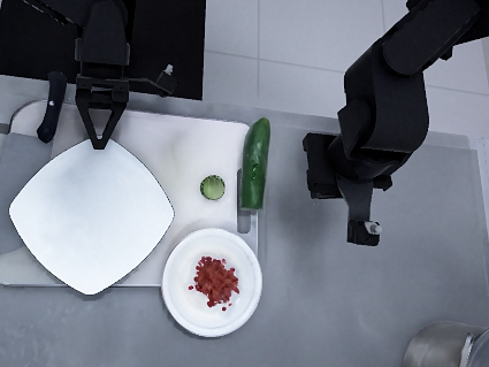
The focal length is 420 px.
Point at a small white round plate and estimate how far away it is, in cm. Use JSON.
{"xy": [184, 304], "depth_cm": 60.7}
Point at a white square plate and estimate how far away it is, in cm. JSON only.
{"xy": [73, 234], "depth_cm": 58.1}
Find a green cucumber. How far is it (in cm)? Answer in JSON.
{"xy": [256, 134], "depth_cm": 67.6}
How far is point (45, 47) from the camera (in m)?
1.226
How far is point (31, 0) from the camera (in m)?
0.535
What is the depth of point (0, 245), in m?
0.574
